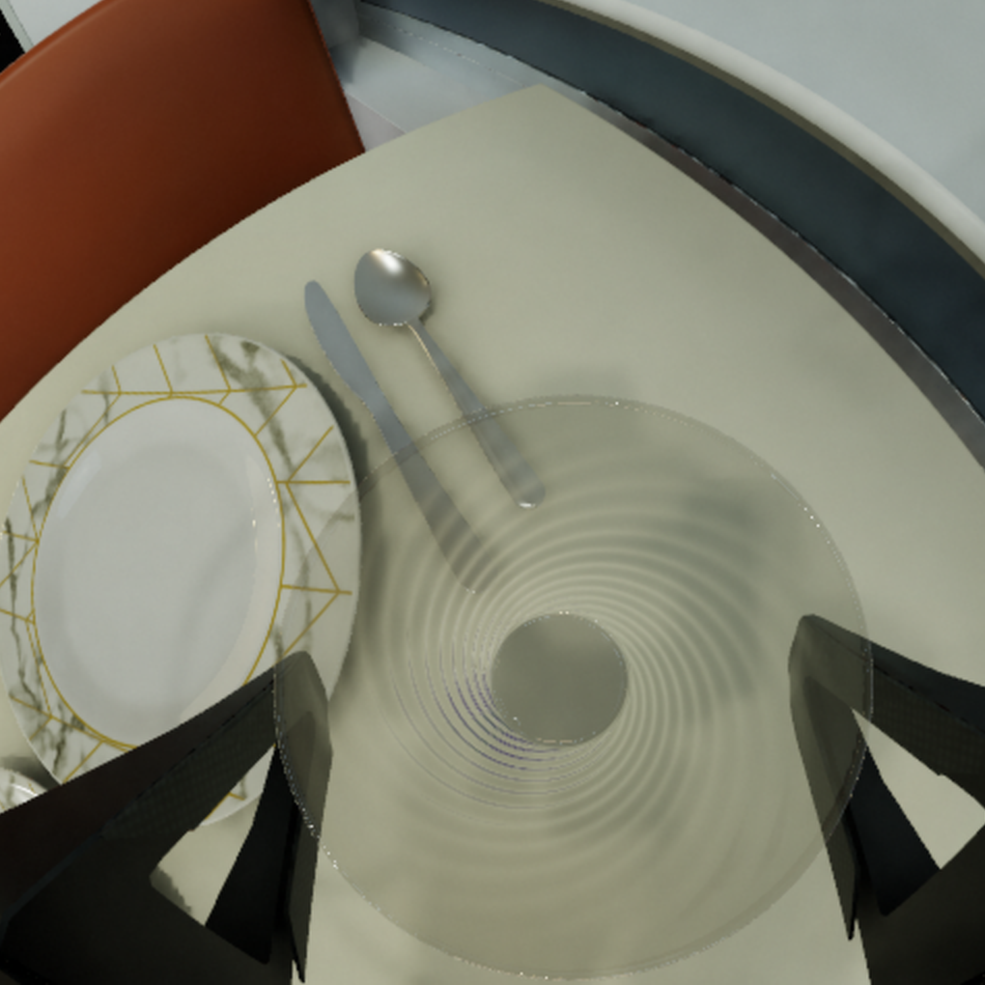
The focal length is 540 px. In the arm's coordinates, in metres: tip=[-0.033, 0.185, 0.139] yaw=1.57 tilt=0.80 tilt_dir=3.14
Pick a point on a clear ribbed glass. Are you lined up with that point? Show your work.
Clear ribbed glass: at (596, 643)
Where the gripper would land if lowered straight down: (551, 674)
Offset right in the picture ≈ 0.018 m
Offset up in the picture ≈ 0.011 m
Picture right, in the arm's axes = (cos(yaw), sin(yaw)) = (cos(1.57), sin(1.57)) = (0.001, 1.000)
Picture up, in the arm's axes = (-sin(yaw), cos(yaw)) = (-1.000, 0.001)
Move = offset right × picture right + offset up × picture up = 0.018 × (0.001, 1.000) + 0.011 × (-1.000, 0.001) = (-0.011, 0.018) m
Target = tip + move = (-0.033, 0.185) + (-0.011, 0.018) = (-0.044, 0.203) m
Length of the move = √((-0.011)² + 0.018²) = 0.021 m
Lined up (within 0.02 m)? 0.021 ≥ 0.02, so no
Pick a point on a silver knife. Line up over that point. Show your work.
Silver knife: at (320, 316)
Where the gripper would land if lowered straight down: (551, 674)
Offset right in the picture ≈ -0.112 m
Offset up in the picture ≈ 0.187 m
Picture right, in the arm's axes = (cos(yaw), sin(yaw)) = (cos(1.57), sin(1.57)) = (0.001, 1.000)
Picture up, in the arm's axes = (-sin(yaw), cos(yaw)) = (-1.000, 0.001)
Move = offset right × picture right + offset up × picture up = -0.112 × (0.001, 1.000) + 0.187 × (-1.000, 0.001) = (-0.187, -0.112) m
Target = tip + move = (-0.033, 0.185) + (-0.187, -0.112) = (-0.220, 0.073) m
Length of the move = √((-0.187)² + (-0.112)²) = 0.218 m
Lined up already (within 0.02 m)? 0.218 ≥ 0.02, so no
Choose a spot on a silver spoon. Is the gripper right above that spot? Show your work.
Silver spoon: at (378, 274)
Where the gripper would land if lowered straight down: (551, 674)
Offset right in the picture ≈ -0.079 m
Offset up in the picture ≈ 0.207 m
Picture right, in the arm's axes = (cos(yaw), sin(yaw)) = (cos(1.57), sin(1.57)) = (0.001, 1.000)
Picture up, in the arm's axes = (-sin(yaw), cos(yaw)) = (-1.000, 0.001)
Move = offset right × picture right + offset up × picture up = -0.079 × (0.001, 1.000) + 0.207 × (-1.000, 0.001) = (-0.207, -0.079) m
Target = tip + move = (-0.033, 0.185) + (-0.207, -0.079) = (-0.240, 0.106) m
Length of the move = √((-0.207)² + (-0.079)²) = 0.222 m
Lined up (within 0.02 m)? 0.222 ≥ 0.02, so no
